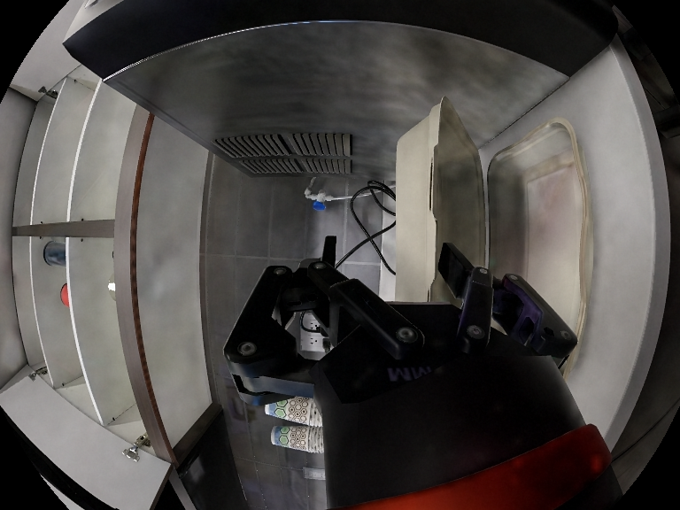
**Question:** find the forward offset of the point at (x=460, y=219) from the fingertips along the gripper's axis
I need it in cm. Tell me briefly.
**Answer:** Something like 10.0 centimetres.

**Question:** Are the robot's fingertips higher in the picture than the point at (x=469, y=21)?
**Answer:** No.

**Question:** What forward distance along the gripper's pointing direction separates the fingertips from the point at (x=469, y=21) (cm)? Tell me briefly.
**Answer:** 0.9 centimetres or so.

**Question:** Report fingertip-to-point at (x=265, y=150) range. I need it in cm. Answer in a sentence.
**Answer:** It's 32.1 centimetres.

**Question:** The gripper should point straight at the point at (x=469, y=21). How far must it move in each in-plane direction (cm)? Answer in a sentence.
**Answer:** That's 5.6 centimetres to the right and 16.9 centimetres up.

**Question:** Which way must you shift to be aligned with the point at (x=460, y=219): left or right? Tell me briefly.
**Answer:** Right for the point at (x=460, y=219).

